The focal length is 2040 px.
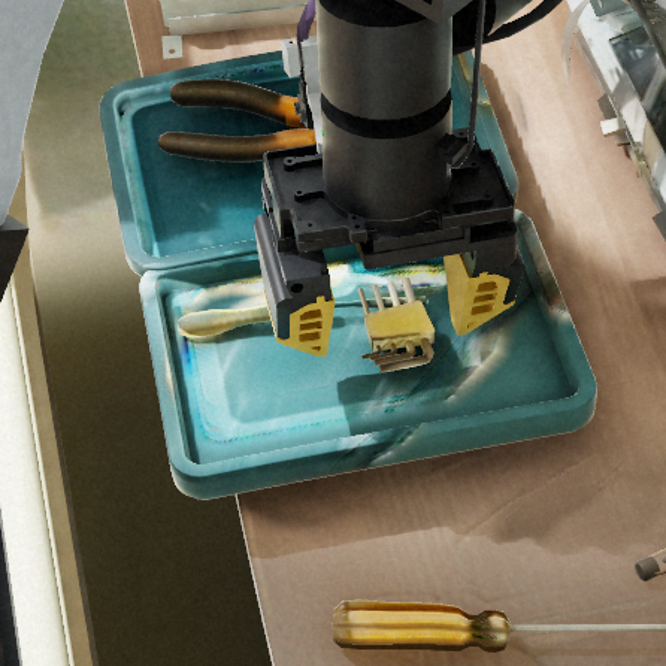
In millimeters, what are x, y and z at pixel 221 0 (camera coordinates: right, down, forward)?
(-62, -187, 1141)

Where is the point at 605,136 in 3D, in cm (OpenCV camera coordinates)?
(14.4, -10.3, 107.2)

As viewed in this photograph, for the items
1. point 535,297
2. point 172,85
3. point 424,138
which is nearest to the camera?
point 424,138

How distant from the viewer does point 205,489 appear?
939 millimetres

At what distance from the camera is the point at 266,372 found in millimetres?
991

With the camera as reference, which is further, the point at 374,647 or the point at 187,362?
the point at 187,362

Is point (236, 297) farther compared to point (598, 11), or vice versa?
point (598, 11)

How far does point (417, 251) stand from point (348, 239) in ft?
0.101

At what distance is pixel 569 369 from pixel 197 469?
0.605 feet

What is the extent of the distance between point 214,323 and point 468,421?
142 millimetres

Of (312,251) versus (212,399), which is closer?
(312,251)

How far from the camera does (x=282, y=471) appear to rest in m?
0.941

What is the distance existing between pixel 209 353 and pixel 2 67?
1.307 feet

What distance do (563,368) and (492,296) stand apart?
0.060m

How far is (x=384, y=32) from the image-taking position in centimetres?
82.0

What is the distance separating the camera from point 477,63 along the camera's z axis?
0.857m

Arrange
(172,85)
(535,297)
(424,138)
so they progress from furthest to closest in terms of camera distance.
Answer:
1. (172,85)
2. (535,297)
3. (424,138)

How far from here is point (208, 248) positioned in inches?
40.68

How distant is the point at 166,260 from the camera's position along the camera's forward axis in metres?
1.030

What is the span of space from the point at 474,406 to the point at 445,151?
15.2 centimetres

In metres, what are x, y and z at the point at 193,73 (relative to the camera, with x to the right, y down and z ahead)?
(-0.076, -0.142, 1.112)

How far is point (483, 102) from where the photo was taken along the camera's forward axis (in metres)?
1.090

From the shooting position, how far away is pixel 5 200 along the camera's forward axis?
0.643m
